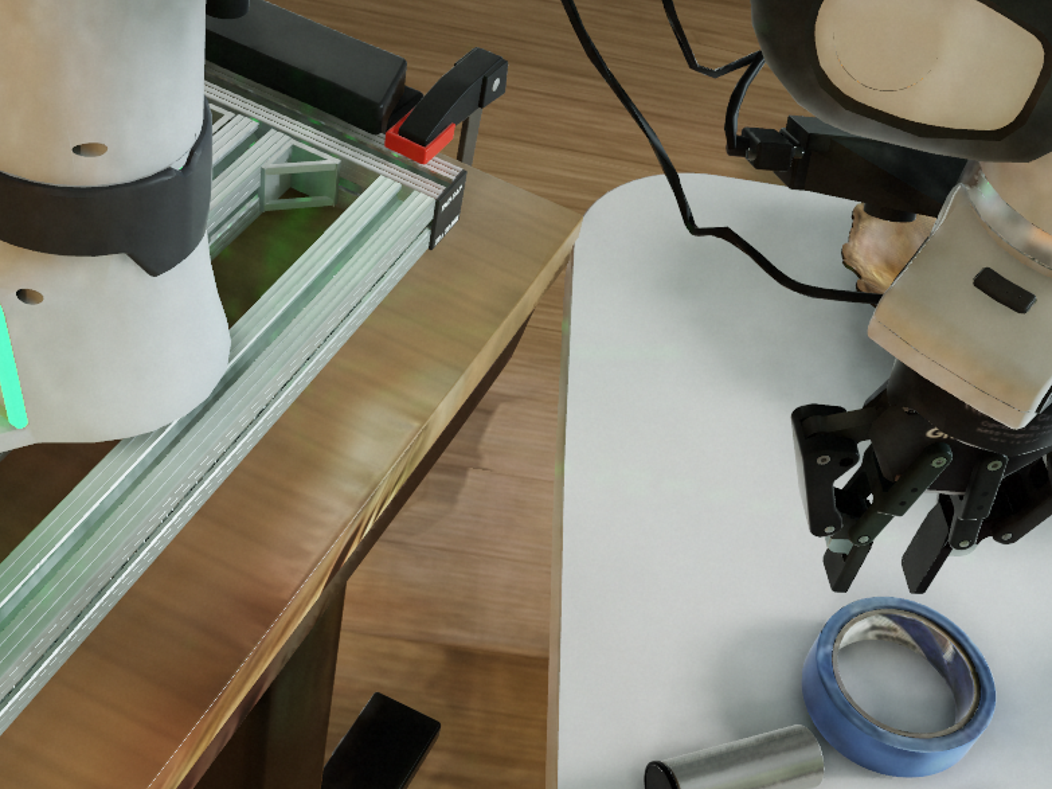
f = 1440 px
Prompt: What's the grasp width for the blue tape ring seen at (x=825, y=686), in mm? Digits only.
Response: 94

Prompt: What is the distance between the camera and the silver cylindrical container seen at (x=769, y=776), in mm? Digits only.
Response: 686

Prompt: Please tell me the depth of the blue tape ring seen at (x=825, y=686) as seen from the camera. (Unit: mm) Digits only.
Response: 731

